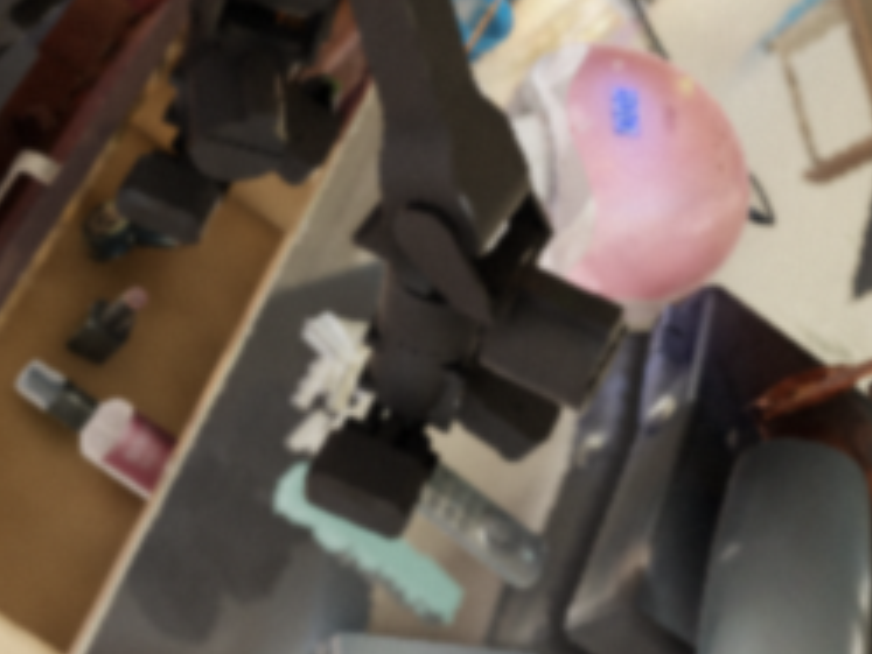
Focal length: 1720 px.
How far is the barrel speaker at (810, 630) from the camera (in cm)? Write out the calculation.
Physical size ~ 9.9 cm
Opposite edges: (700, 616), (871, 639)
Size in pixels = sqrt((871 - 700)**2 + (639 - 616)**2) = 173 px
Depth = focal length * physical size / size in pixels = 1720 * 9.9 / 173 = 98.4 cm
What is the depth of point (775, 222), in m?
1.43
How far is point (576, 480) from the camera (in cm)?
119.2
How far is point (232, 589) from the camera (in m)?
1.02
